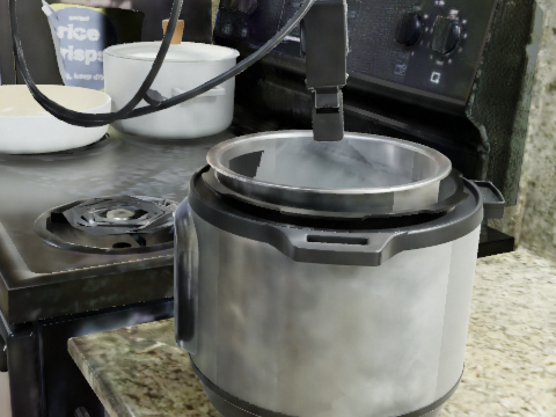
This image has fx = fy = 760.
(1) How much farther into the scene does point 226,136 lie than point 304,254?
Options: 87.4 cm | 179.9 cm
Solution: 87.4 cm
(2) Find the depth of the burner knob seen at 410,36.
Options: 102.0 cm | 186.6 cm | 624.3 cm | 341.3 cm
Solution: 102.0 cm
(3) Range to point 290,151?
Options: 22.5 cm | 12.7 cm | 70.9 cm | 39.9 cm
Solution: 70.9 cm
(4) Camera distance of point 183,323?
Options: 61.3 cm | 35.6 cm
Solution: 61.3 cm
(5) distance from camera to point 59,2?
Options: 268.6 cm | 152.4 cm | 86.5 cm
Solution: 152.4 cm
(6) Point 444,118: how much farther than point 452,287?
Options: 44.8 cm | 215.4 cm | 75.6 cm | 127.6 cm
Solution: 44.8 cm
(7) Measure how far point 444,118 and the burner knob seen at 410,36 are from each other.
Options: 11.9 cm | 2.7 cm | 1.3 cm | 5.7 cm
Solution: 11.9 cm
